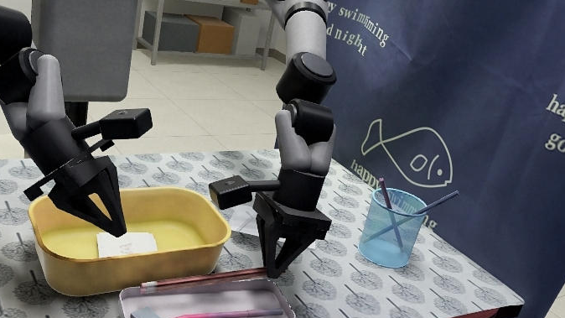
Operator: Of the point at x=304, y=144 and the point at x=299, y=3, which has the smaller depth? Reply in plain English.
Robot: That's the point at x=304, y=144.
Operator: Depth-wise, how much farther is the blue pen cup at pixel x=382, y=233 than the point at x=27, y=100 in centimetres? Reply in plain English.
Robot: 26.4cm farther.
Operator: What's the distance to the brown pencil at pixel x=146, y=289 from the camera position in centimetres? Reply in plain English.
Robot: Somewhere near 68.8cm.
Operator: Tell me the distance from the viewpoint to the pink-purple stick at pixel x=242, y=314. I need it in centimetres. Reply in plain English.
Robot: Approximately 71.6cm.
